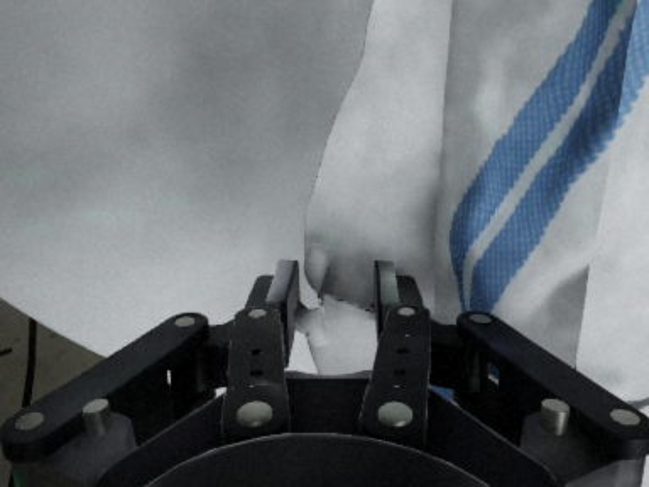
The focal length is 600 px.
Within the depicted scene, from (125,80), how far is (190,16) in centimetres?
5.2

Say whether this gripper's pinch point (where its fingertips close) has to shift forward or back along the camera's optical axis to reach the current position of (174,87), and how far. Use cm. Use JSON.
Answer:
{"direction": "forward", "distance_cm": 14.7}

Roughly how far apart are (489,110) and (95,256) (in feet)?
0.95

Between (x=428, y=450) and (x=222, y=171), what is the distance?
29.7 cm

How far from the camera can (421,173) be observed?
0.19 m

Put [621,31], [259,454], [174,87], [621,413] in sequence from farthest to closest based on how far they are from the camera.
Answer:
[174,87], [621,31], [621,413], [259,454]

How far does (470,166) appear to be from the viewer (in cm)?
17.6

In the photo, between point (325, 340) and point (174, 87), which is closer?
point (325, 340)

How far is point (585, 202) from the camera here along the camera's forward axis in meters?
0.15

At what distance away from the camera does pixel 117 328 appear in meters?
0.40

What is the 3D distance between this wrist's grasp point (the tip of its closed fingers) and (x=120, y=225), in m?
0.21

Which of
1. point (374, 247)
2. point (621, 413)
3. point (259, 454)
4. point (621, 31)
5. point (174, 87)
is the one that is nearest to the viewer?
point (259, 454)

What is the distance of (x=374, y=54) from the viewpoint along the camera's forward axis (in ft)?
0.59

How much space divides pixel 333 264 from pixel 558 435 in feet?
0.34

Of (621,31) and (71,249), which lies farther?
(71,249)

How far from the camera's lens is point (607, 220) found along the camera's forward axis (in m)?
0.16

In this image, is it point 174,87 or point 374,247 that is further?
point 174,87

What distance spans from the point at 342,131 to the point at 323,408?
0.10 metres

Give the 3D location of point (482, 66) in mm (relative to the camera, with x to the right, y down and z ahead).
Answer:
(45, -50, 169)

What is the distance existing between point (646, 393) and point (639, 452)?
7.4 centimetres

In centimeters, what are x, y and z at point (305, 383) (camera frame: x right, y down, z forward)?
(-0.4, 3.1, 13.5)

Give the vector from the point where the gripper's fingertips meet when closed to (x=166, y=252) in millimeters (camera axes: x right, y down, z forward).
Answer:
(-107, -8, 182)

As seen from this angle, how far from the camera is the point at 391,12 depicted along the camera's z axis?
0.18 m

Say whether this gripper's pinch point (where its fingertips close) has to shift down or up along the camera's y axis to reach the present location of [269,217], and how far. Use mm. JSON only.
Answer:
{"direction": "up", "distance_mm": 31}

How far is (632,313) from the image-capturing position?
0.541ft

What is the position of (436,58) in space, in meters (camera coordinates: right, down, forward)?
(0.033, -0.055, 0.178)

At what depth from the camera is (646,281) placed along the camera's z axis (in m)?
0.16
